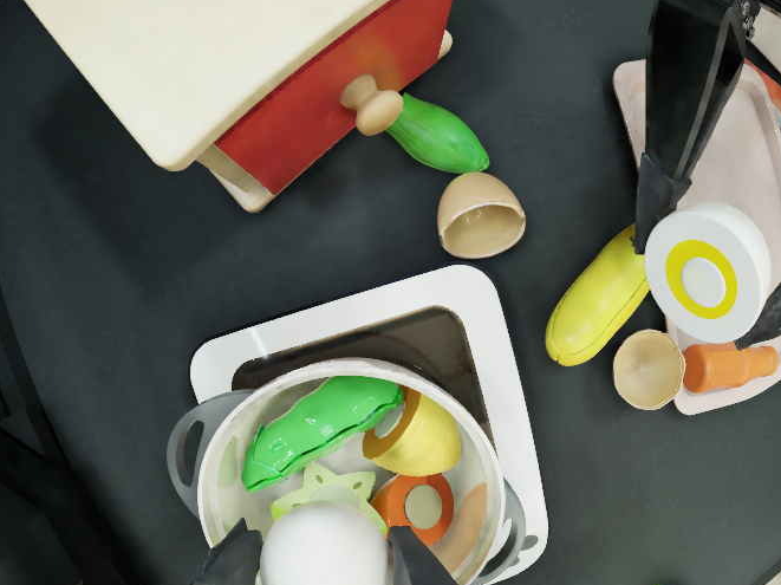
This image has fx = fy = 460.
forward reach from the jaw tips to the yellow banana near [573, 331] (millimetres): 93
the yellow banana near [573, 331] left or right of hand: right
